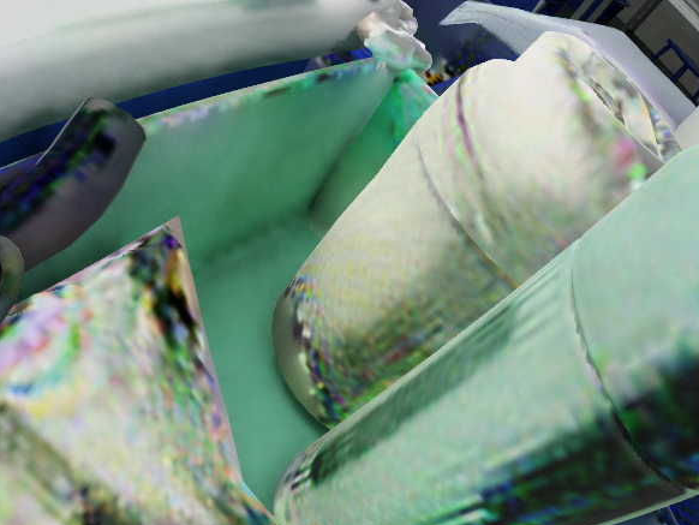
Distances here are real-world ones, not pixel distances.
Question: Pixel <372, 118> from pixel <215, 63>, distance?
Answer: Approx. 0.111 m

Question: By what amount is pixel <372, 118> deeper than pixel <288, 305>?
Answer: Approx. 0.050 m

Question: Say the depth of pixel <414, 400>.
Answer: Approx. 0.193 m

